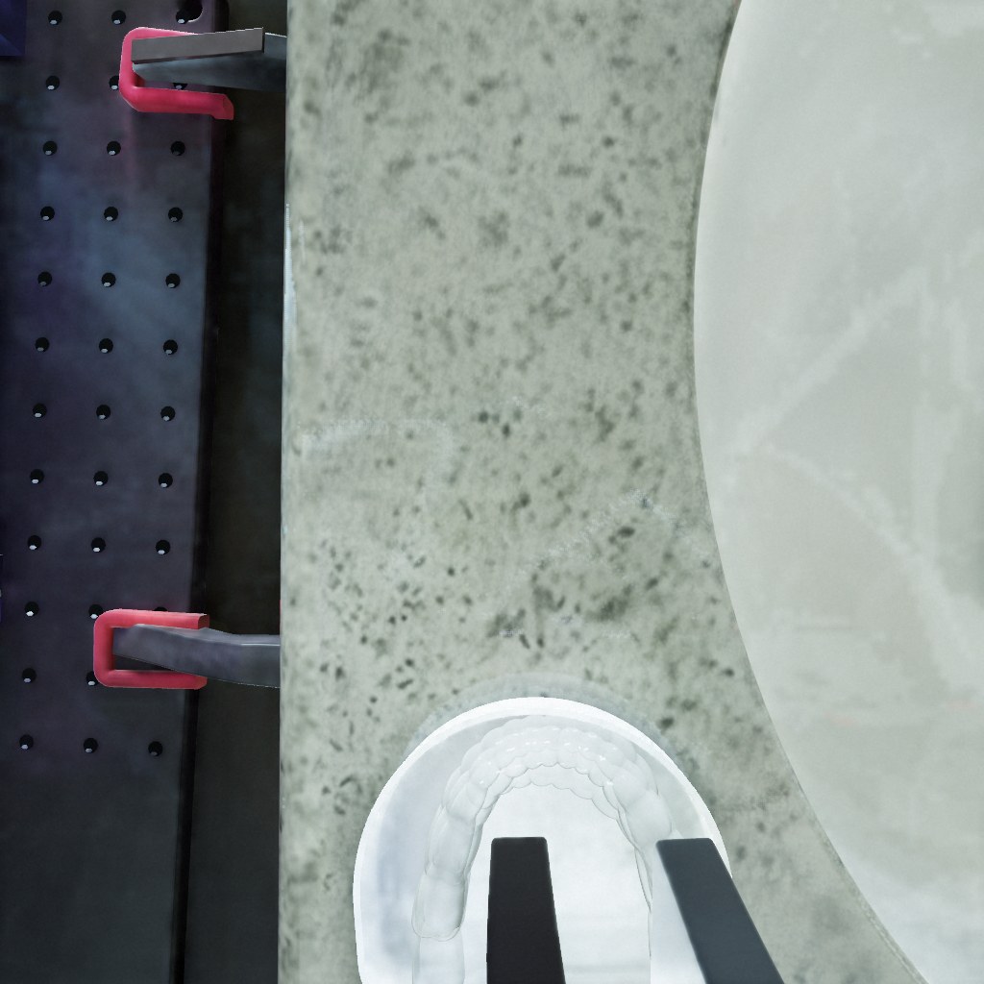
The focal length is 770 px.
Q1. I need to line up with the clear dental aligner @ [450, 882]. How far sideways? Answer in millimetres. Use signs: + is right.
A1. -22

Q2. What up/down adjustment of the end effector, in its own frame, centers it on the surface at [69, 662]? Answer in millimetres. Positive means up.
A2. -21

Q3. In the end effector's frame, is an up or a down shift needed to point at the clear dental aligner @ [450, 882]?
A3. down

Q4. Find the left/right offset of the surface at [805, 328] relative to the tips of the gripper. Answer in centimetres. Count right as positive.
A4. 10.5

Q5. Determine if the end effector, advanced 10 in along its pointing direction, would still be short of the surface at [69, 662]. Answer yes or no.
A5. no

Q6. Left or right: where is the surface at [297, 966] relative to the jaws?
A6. left

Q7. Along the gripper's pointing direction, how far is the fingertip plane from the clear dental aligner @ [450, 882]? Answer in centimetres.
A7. 5.8

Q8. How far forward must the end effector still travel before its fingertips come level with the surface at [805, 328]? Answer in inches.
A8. 7.8

